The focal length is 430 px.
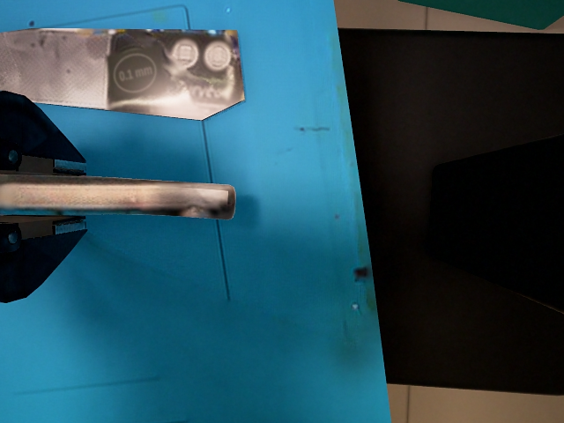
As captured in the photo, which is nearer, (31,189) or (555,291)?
(31,189)

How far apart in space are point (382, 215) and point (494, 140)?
209 mm

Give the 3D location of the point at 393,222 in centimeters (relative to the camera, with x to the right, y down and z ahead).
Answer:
(17.8, 1.8, 69.1)

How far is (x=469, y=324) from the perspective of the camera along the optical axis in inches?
27.20

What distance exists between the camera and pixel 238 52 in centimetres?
17.3

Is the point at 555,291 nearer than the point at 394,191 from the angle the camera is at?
Yes

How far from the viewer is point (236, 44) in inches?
6.79

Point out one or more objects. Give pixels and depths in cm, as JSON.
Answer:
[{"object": "metal pry blade", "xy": [33, 64], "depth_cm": 17.6}]

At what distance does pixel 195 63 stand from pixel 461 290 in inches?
25.04

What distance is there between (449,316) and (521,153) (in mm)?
359

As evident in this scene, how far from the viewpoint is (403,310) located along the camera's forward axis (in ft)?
2.279

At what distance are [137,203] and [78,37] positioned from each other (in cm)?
7.9

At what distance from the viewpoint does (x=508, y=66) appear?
2.221 ft

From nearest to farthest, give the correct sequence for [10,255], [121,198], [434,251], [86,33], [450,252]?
[10,255], [121,198], [86,33], [450,252], [434,251]

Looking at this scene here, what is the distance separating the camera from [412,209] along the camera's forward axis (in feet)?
2.261

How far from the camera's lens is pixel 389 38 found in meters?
0.683

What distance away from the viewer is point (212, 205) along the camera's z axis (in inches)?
5.93

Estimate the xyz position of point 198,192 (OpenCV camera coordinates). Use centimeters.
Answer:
(-2.9, -0.7, 15.1)
